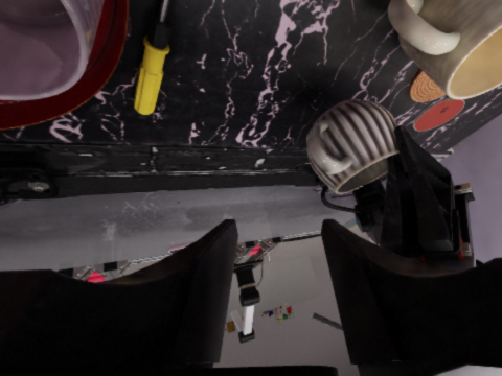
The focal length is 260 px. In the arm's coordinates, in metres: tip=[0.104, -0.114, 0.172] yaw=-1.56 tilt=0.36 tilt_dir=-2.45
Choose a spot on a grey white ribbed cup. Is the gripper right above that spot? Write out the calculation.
Grey white ribbed cup: at (361, 149)
Where the gripper would land: (222, 22)
Offset right in the picture ≈ 0.097 m
Offset up in the picture ≈ -0.069 m
Picture right, in the arm's axes = (cos(yaw), sin(yaw)) = (cos(-1.56), sin(-1.56)) = (0.011, -1.000)
Picture up, in the arm's axes = (-sin(yaw), cos(yaw)) = (1.000, 0.011)
Move = offset right · picture right + offset up · picture up = 0.097 · (0.011, -1.000) + (-0.069) · (1.000, 0.011) = (-0.068, -0.098) m
Goal = tip + move = (0.104, -0.114) + (-0.068, -0.098) = (0.036, -0.212) m
Distance to move = √((-0.068)² + (-0.098)²) = 0.119 m
Lined up (within 0.02 m)? 0.119 ≥ 0.02, so no
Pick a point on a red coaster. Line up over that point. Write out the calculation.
Red coaster: at (446, 108)
Where the gripper would land: (222, 22)
Offset right in the picture ≈ 0.340 m
Offset up in the picture ≈ -0.210 m
Picture right, in the arm's axes = (cos(yaw), sin(yaw)) = (cos(-1.56), sin(-1.56)) = (0.011, -1.000)
Picture up, in the arm's axes = (-sin(yaw), cos(yaw)) = (1.000, 0.011)
Move = offset right · picture right + offset up · picture up = 0.340 · (0.011, -1.000) + (-0.210) · (1.000, 0.011) = (-0.206, -0.342) m
Goal = tip + move = (0.104, -0.114) + (-0.206, -0.342) = (-0.102, -0.456) m
Distance to move = √((-0.206)² + (-0.342)²) = 0.399 m
Lined up before moving (within 0.02 m)? 0.399 ≥ 0.02, so no
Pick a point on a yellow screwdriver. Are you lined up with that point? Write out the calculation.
Yellow screwdriver: at (146, 85)
Where the gripper would land: (222, 22)
Offset right in the picture ≈ -0.081 m
Offset up in the picture ≈ -0.030 m
Picture right, in the arm's axes = (cos(yaw), sin(yaw)) = (cos(-1.56), sin(-1.56)) = (0.011, -1.000)
Picture up, in the arm's axes = (-sin(yaw), cos(yaw)) = (1.000, 0.011)
Move = offset right · picture right + offset up · picture up = -0.081 · (0.011, -1.000) + (-0.030) · (1.000, 0.011) = (-0.031, 0.081) m
Goal = tip + move = (0.104, -0.114) + (-0.031, 0.081) = (0.073, -0.033) m
Distance to move = √((-0.031)² + 0.081²) = 0.087 m
Lined up (within 0.02 m)? 0.087 ≥ 0.02, so no
